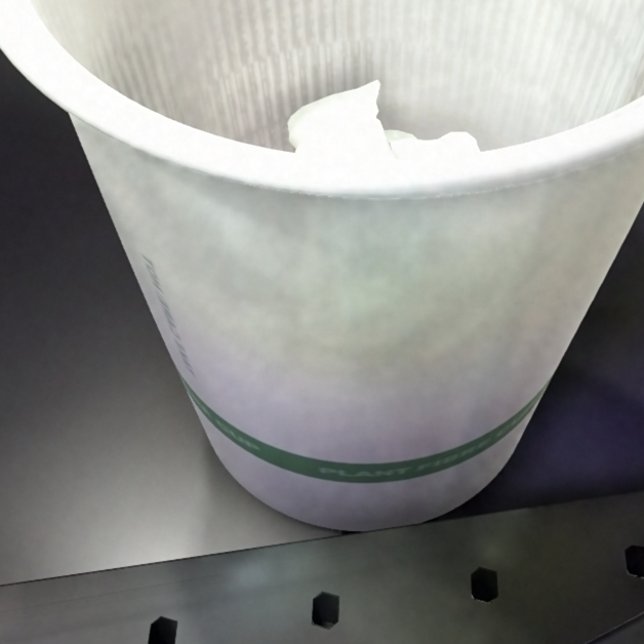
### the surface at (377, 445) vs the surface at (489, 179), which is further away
the surface at (377, 445)

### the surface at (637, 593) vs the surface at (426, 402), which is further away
the surface at (637, 593)

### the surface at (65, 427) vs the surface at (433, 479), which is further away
the surface at (65, 427)

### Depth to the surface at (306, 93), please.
about 0.193 m

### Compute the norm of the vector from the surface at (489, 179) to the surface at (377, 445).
about 0.069 m

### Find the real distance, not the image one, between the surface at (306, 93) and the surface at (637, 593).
about 0.100 m

